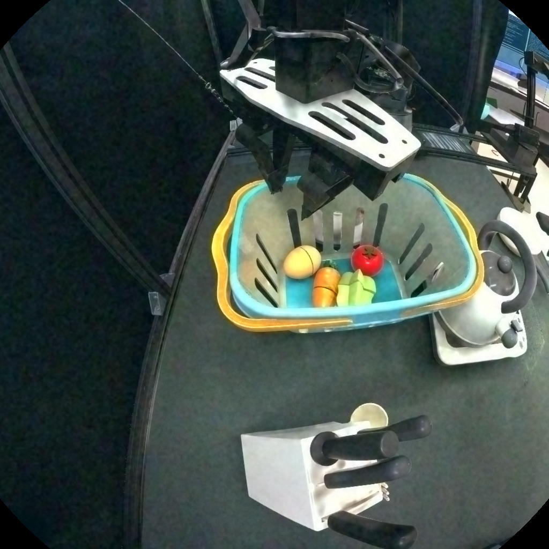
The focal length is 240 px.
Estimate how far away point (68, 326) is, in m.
0.18
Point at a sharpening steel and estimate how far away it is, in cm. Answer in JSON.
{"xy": [387, 442], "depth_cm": 8.7}
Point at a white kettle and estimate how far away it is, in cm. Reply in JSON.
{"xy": [463, 321], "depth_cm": 20.7}
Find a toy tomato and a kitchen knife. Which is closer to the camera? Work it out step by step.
Toy tomato: at (373, 259), depth ≈ 30.4 cm
Kitchen knife: at (339, 525), depth ≈ 8.1 cm
Depths: 8.1 < 30.4
Answer: kitchen knife
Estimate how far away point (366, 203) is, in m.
0.30
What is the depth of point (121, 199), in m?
0.26
